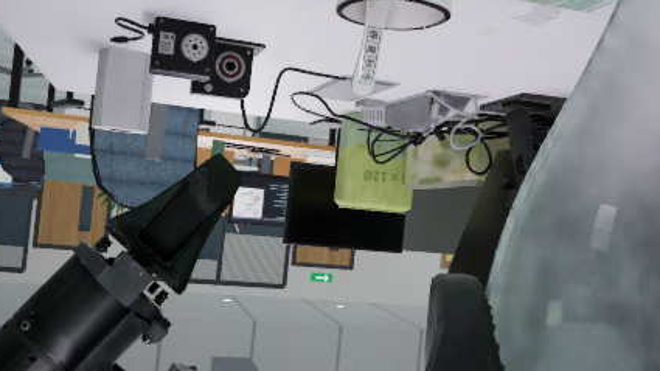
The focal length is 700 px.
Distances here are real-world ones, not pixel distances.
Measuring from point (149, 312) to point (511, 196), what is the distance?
43.23 inches

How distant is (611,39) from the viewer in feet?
0.327

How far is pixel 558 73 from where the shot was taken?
3.433 feet

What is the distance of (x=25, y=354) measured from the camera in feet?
1.186

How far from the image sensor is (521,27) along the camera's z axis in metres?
0.809

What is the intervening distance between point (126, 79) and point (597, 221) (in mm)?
1150

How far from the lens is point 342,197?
1.700 meters

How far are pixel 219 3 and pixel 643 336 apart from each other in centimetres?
77.9

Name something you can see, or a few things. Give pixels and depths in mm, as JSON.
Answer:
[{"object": "white spoon", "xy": [373, 38], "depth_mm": 499}]

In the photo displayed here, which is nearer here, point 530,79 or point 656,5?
point 656,5

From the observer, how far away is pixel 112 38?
3.597ft

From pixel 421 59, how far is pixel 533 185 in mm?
956

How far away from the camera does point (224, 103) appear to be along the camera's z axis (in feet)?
5.990

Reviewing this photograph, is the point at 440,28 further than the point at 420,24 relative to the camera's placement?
Yes

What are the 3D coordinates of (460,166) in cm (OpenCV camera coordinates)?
(30.3, -4.3, 164.0)

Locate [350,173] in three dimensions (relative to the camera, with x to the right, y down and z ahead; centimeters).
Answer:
(4.9, -3.0, 169.8)

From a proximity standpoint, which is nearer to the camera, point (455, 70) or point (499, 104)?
point (455, 70)

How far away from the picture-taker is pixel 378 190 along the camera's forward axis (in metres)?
1.714
